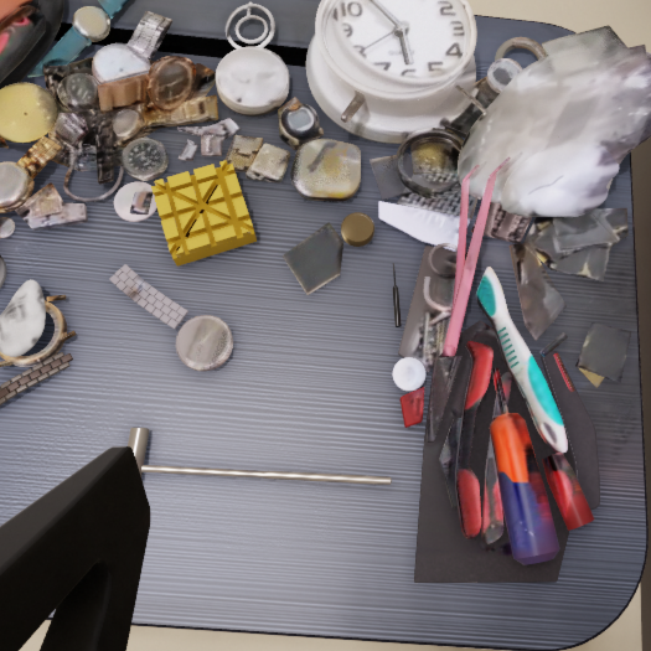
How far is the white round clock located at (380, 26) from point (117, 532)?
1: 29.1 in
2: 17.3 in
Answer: 2
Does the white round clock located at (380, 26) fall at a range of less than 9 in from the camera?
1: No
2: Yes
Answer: 1
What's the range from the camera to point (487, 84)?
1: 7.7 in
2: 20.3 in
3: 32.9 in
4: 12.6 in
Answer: 2
